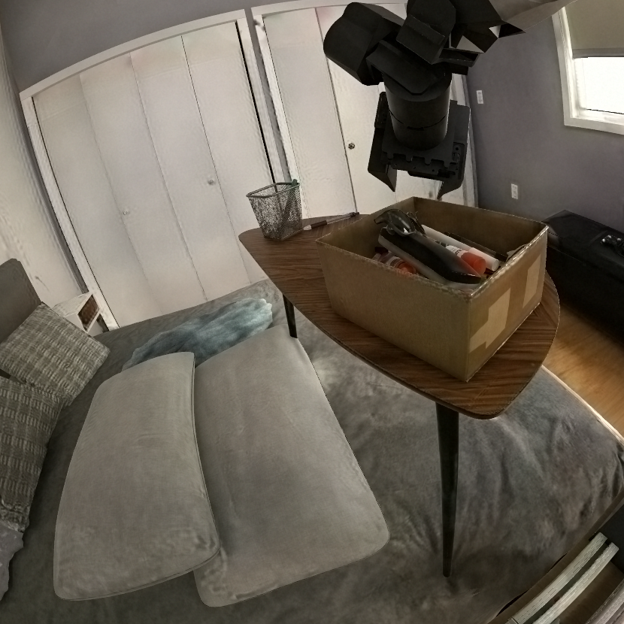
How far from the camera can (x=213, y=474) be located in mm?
680

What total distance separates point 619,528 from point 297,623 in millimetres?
593

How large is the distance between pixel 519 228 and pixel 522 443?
0.565 m

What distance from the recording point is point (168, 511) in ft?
1.604

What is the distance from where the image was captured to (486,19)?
15.5 centimetres

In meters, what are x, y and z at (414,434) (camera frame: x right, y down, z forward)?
(0.251, 0.307, 0.828)

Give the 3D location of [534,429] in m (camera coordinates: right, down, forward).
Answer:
(0.542, 0.296, 0.728)

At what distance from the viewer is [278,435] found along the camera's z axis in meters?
0.722

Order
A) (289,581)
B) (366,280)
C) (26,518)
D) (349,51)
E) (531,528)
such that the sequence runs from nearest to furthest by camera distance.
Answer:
(349,51) → (366,280) → (289,581) → (531,528) → (26,518)

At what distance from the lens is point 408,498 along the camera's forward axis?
0.699 m

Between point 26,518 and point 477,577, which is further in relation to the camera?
point 26,518

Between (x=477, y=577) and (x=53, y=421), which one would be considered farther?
(x=53, y=421)

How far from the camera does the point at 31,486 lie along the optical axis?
2.308ft

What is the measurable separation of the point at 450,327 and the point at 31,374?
1.485 metres

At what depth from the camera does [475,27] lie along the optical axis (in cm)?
17.1

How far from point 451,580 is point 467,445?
321 millimetres

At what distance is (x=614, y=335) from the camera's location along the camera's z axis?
1406 millimetres
